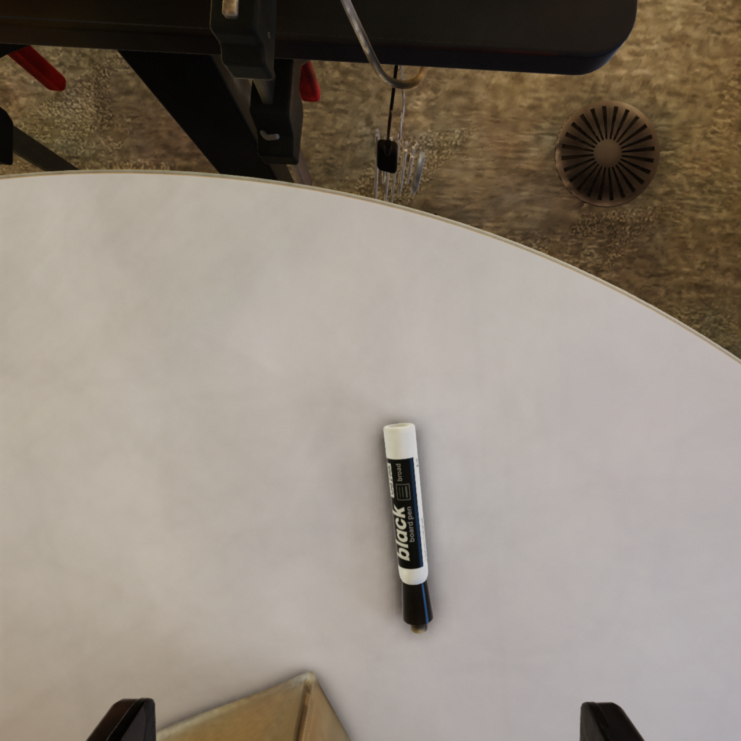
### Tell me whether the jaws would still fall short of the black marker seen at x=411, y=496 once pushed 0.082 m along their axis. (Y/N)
Y

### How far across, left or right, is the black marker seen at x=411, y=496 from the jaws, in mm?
For the black marker seen at x=411, y=496: 24 mm to the right.

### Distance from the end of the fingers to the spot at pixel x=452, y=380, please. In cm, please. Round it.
roughly 19 cm

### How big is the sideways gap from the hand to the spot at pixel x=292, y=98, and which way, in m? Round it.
Best guess: 0.05 m to the left.

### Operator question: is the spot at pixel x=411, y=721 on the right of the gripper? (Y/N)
Y

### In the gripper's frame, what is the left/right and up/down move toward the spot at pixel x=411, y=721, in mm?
The in-plane displacement from the gripper axis to the spot at pixel x=411, y=721 amounts to 27 mm to the right and 153 mm down.

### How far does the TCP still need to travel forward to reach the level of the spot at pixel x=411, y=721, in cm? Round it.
That'd be 17 cm.

